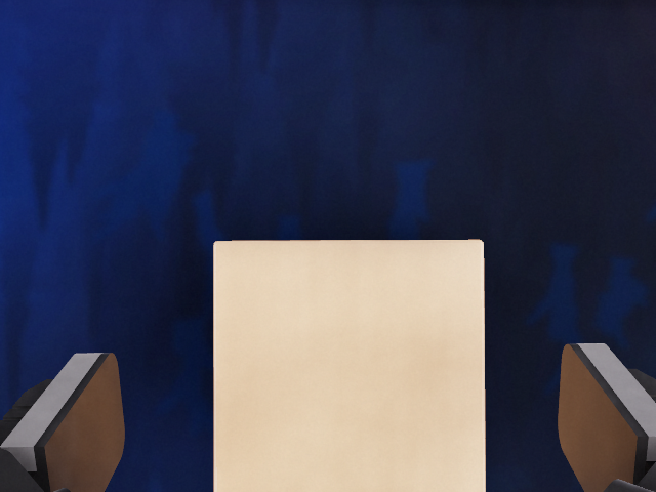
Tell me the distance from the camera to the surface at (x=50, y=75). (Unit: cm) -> Roughly 23.2 cm
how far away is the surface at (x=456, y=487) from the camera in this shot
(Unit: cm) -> Roughly 16.8 cm
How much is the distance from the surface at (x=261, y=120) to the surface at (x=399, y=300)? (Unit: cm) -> Roughly 8.6 cm
